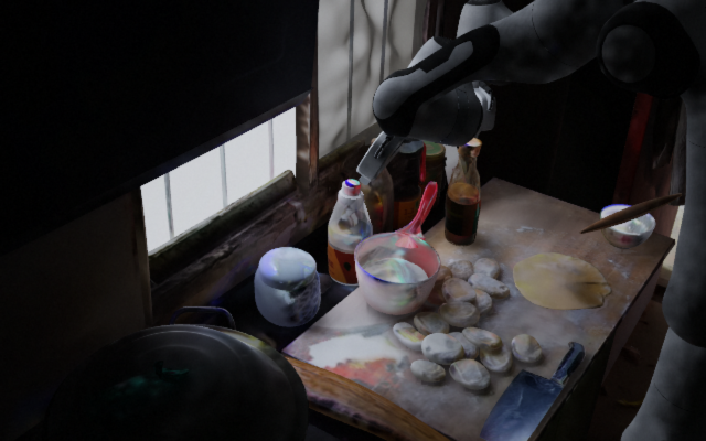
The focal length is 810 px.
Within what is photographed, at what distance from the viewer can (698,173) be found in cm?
97.5

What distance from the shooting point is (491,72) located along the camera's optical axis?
111.3 cm

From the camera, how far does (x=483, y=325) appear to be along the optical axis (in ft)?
4.896

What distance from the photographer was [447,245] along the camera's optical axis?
1.714 metres

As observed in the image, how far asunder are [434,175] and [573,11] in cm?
79.8

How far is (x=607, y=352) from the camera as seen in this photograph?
6.331 feet

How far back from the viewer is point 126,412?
1002 mm

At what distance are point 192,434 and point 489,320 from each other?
0.691 metres

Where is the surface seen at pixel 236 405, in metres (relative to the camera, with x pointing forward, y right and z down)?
(1.035, -0.149, 0.237)

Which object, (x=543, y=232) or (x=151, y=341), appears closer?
(x=151, y=341)

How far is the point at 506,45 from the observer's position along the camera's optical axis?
109.0cm

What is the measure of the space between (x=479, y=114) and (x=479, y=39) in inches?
7.35

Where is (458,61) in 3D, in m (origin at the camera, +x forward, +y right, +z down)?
(1.129, 0.148, -0.223)

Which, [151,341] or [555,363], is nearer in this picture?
[151,341]

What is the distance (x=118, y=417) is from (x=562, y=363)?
0.756 metres

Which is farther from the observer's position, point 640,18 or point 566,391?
point 566,391

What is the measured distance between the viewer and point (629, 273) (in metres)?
1.650
